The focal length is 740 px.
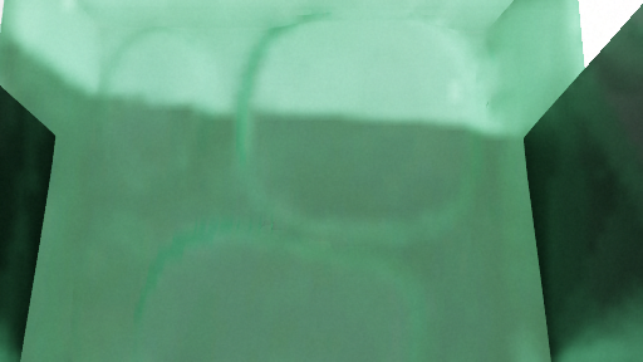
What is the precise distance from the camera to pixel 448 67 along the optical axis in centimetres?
6.9

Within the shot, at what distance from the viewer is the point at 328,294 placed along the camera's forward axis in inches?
2.50

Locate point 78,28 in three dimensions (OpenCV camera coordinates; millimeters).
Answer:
(-23, -15, 71)

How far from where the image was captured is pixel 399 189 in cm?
6.6

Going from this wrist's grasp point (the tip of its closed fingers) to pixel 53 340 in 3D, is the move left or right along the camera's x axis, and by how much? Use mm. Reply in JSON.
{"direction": "left", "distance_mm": 19}

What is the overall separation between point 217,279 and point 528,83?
0.034 m

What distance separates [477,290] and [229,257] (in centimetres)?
2.2

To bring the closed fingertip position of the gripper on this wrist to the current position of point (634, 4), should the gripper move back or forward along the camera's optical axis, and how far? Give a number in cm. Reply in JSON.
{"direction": "forward", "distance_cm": 17.8}

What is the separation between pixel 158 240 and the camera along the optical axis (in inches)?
2.62

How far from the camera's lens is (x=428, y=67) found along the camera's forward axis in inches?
2.69

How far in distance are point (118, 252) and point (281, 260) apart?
1.5 cm

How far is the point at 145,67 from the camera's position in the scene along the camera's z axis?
0.229 feet

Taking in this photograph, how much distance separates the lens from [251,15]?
0.234ft

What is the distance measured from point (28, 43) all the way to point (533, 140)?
46mm

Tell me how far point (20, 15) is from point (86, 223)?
0.065ft

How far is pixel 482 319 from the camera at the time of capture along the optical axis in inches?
2.56

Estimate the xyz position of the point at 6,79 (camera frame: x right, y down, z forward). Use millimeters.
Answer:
(-28, -9, 66)

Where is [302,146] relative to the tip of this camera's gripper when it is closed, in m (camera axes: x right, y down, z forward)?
(0.002, -0.009, -0.019)

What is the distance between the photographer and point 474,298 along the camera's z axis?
0.065 meters

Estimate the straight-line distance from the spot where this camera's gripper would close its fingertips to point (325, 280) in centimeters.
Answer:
2.3

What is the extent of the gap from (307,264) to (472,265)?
0.59 inches

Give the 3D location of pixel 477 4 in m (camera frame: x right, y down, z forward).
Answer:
(0.015, -0.017, 0.071)
